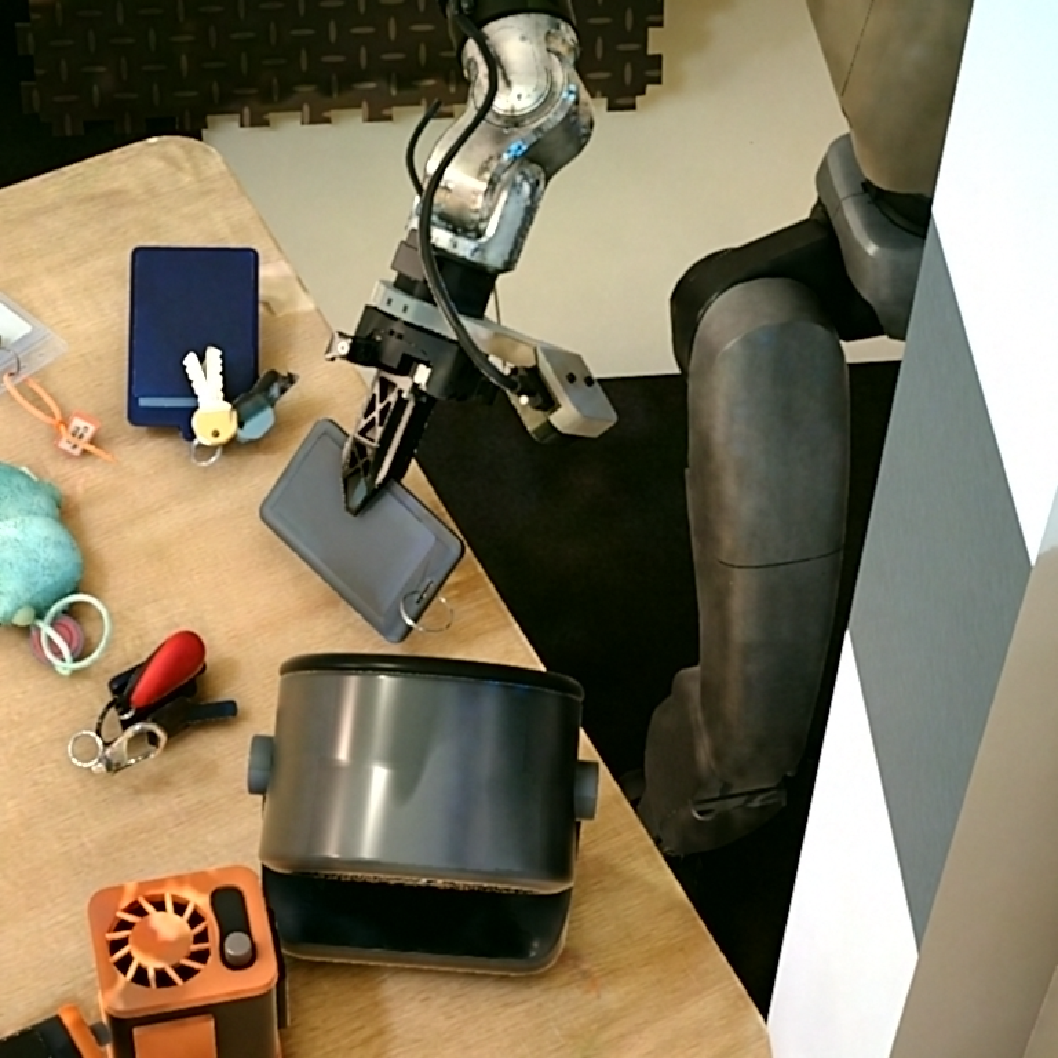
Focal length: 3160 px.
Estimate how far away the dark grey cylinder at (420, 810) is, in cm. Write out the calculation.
Actual span ≈ 14.8 cm
Edge pixels: (261, 799), (581, 823)
Apparent span = sqrt((581 - 261)^2 + (823 - 799)^2) = 321 px
Depth = focal length * actual span / apparent span = 3160 * 14.8 / 321 = 145.7 cm
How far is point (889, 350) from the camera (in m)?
2.777
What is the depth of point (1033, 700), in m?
1.033
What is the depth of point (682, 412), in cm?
272.1
